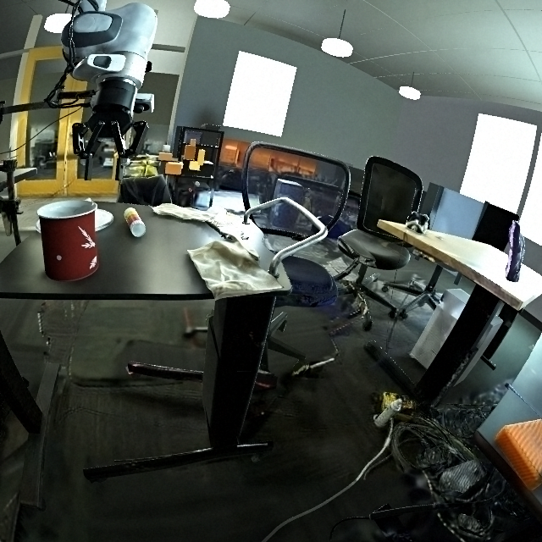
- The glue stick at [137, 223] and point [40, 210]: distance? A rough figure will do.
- Around 21 cm.
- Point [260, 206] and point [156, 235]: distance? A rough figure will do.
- Around 28 cm.
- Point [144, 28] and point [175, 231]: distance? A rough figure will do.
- Around 43 cm.
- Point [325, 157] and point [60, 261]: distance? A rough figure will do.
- Around 120 cm.
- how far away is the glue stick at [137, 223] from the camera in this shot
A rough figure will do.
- About 48 cm from the camera.
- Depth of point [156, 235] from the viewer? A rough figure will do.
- Depth: 51 cm.
